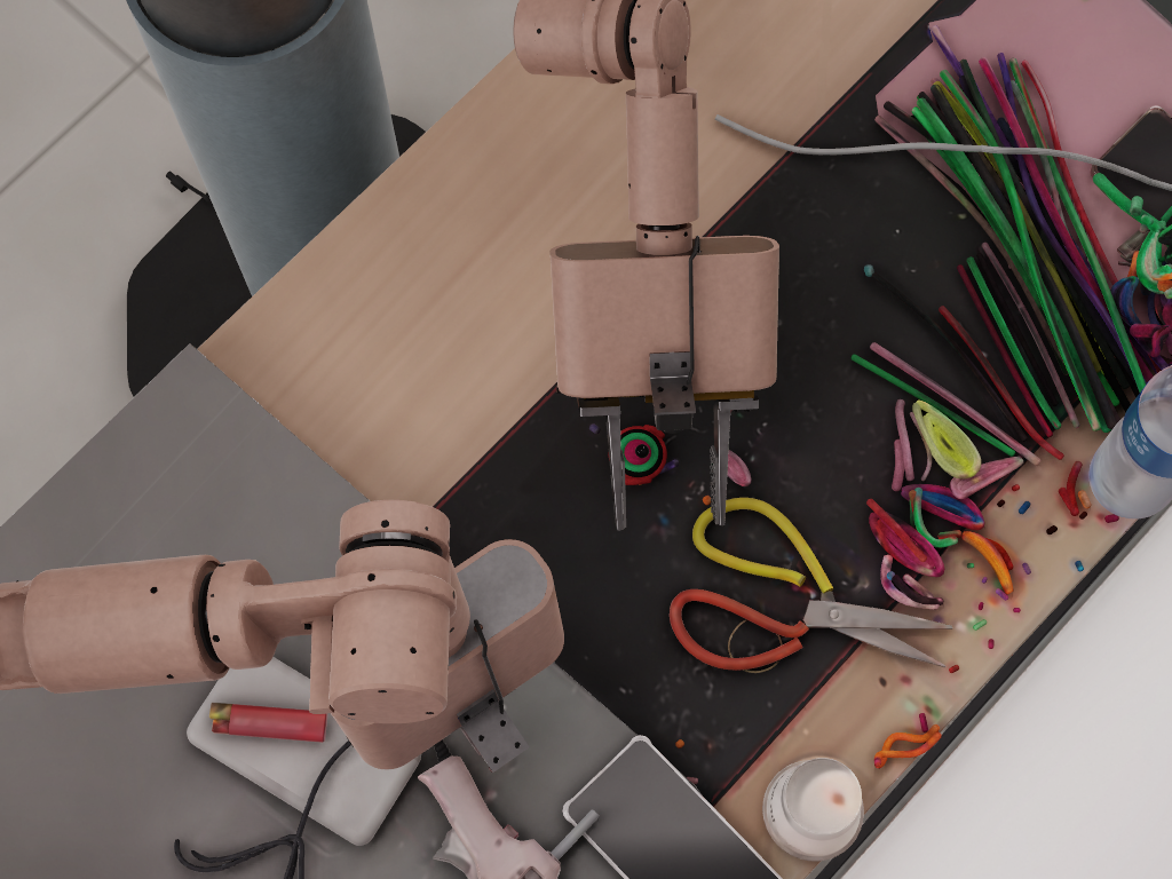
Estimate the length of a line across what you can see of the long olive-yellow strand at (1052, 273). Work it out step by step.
Real span ≈ 13.7 cm
Edges: (1019, 204), (1100, 370)
Apparent span = √((1100 - 1019)² + (370 - 204)²) = 185 px
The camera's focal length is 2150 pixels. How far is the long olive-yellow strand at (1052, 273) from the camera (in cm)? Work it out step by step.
Distance from the camera = focal length × real span / apparent span = 2150 × 13.7 / 185 = 159.2 cm
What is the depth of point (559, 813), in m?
1.473
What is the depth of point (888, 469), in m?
1.557
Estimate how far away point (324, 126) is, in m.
1.712
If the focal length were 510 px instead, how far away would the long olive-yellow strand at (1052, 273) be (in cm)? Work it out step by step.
Distance from the camera = focal length × real span / apparent span = 510 × 13.7 / 185 = 37.8 cm
